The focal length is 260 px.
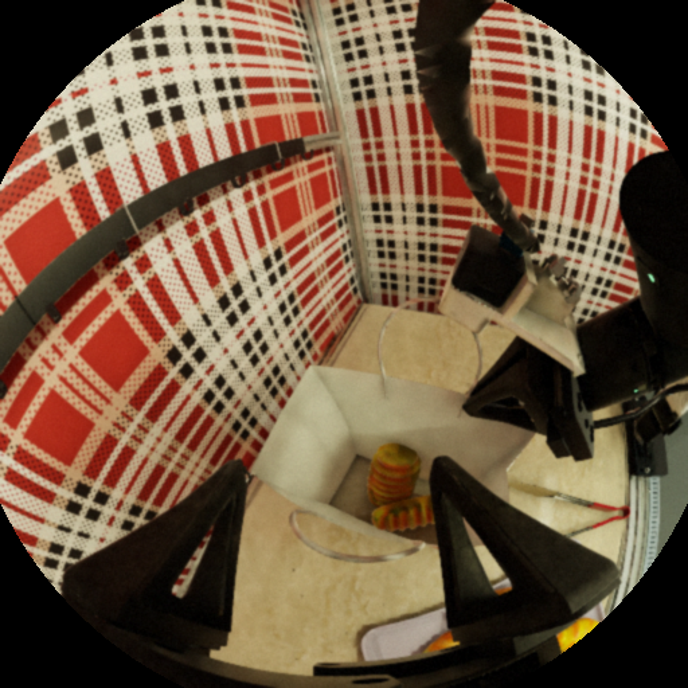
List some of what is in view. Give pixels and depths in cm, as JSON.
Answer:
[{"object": "white paper bag", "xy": [324, 406], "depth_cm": 29.1}, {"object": "striped bread", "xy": [383, 487], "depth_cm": 31.0}]

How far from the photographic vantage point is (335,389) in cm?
26.9

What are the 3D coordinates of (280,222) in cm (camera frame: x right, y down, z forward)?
(-11.2, -21.3, 41.4)

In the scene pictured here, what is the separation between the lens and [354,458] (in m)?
0.431

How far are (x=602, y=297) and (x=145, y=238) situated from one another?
2.950 feet

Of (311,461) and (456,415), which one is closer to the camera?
(456,415)

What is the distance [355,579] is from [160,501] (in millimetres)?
324

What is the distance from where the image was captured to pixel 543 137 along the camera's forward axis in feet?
0.913

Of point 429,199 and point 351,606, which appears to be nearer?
point 351,606

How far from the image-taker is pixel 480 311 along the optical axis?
11.8cm

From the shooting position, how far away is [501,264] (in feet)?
0.319

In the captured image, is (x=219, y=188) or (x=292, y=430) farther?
(x=219, y=188)

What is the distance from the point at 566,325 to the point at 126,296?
376mm

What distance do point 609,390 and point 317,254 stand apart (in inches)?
21.68

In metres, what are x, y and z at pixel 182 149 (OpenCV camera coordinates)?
(-0.191, -0.229, 0.205)

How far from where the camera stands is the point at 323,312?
0.630 metres

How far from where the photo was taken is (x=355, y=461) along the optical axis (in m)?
0.428

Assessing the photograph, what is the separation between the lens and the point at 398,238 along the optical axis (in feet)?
1.996
